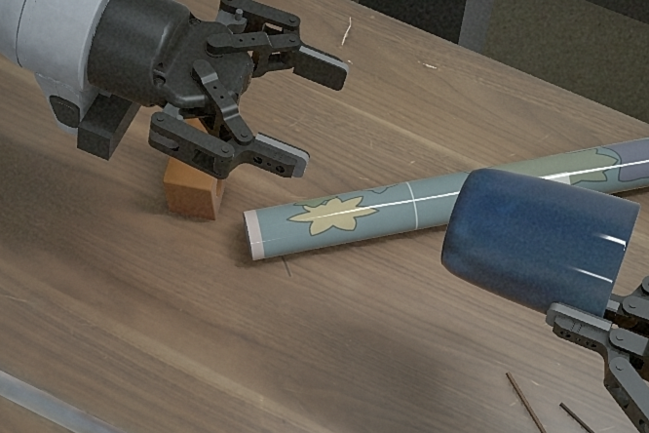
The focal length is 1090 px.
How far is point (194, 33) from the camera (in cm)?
75.8
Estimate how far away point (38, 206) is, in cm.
95.2
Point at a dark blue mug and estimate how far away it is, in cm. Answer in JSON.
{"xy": [570, 262], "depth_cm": 64.4}
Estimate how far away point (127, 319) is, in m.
0.903
